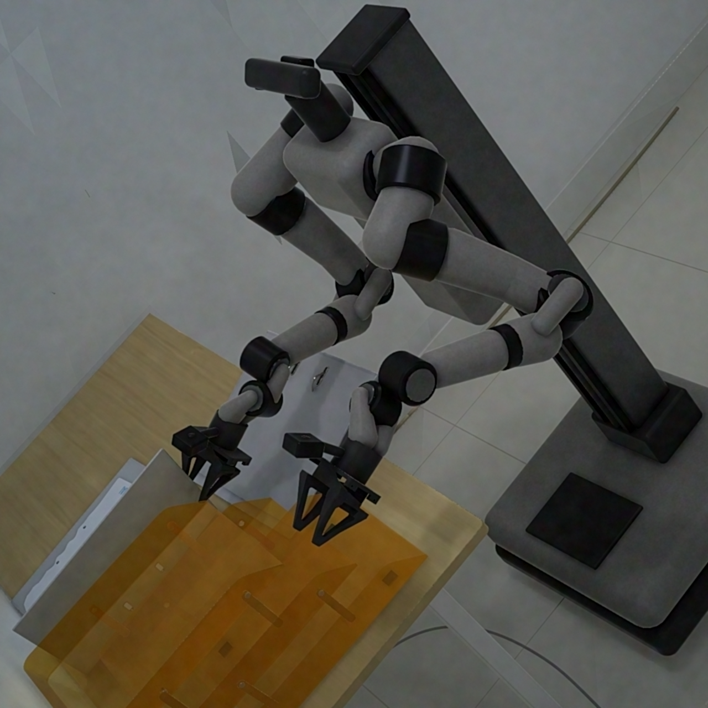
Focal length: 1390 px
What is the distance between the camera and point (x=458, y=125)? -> 7.1 feet
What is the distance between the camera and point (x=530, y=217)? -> 7.5 feet
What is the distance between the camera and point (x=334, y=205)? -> 7.1 feet
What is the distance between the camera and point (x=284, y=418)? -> 7.8 feet
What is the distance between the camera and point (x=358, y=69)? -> 6.7 feet
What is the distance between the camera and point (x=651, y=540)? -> 8.2 feet
